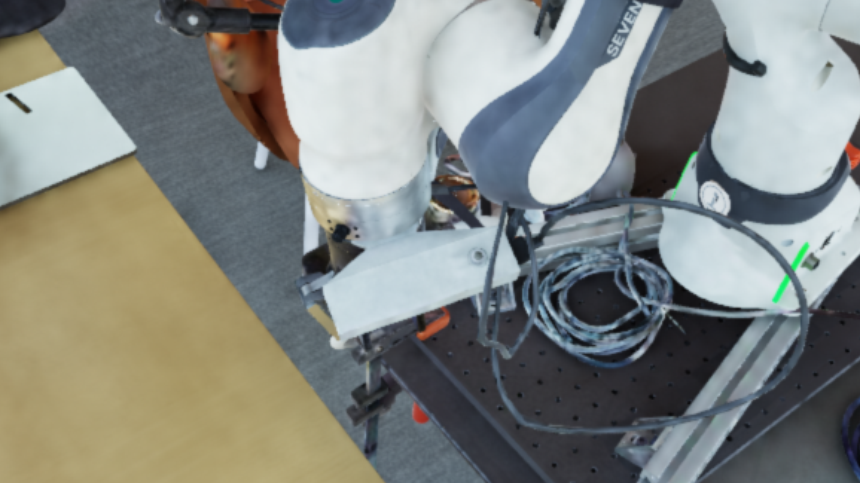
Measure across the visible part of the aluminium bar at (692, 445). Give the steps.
True span ≈ 4.0 cm
Endpoints: (672, 431), (711, 458)
Span in pixels = √((711 - 672)² + (458 - 431)²) = 47 px
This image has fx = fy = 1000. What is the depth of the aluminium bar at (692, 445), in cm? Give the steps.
Distance = focal length × true span / span in pixels = 1000 × 4.0 / 47 = 85.1 cm
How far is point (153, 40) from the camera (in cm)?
259.6
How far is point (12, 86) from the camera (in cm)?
136.4
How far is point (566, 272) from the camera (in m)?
1.048
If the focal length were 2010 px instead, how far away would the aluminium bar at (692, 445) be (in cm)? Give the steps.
Distance = focal length × true span / span in pixels = 2010 × 4.0 / 47 = 171.1 cm
